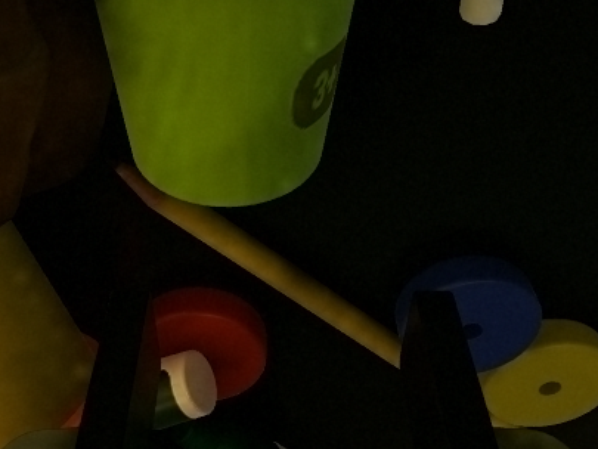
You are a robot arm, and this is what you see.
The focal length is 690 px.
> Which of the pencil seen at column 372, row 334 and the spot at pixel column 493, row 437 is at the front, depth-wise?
spot at pixel column 493, row 437
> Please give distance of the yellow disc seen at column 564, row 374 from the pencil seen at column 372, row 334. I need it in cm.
6
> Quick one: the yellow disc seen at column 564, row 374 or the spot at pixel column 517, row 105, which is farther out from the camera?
yellow disc seen at column 564, row 374
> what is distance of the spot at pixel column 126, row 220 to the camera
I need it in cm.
17
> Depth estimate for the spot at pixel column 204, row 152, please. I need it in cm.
11
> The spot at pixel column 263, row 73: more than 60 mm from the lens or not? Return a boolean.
true
